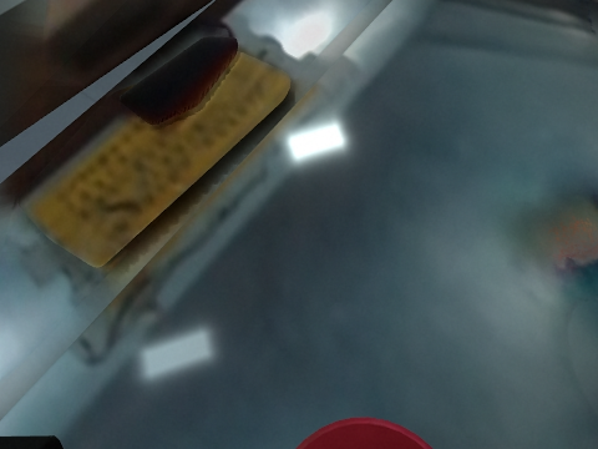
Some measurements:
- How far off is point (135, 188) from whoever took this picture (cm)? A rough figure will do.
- 43cm.
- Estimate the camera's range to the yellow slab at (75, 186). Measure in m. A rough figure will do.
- 0.45m.
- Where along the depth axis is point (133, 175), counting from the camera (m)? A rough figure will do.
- 0.44m.
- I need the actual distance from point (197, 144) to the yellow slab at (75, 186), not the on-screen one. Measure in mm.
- 137mm.
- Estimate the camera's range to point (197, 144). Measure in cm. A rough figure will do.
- 45cm.
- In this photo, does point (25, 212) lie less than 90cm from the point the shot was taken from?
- Yes.
